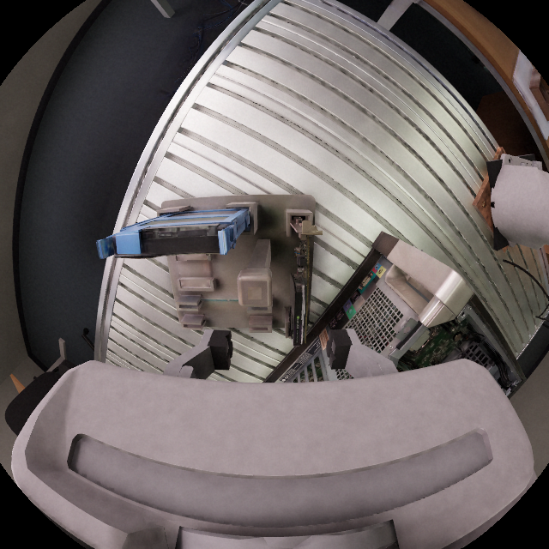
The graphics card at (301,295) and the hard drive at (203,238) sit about 142 millimeters from each other.
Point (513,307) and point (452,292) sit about 530 millimeters from each other.
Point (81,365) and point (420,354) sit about 500 millimeters from each other.
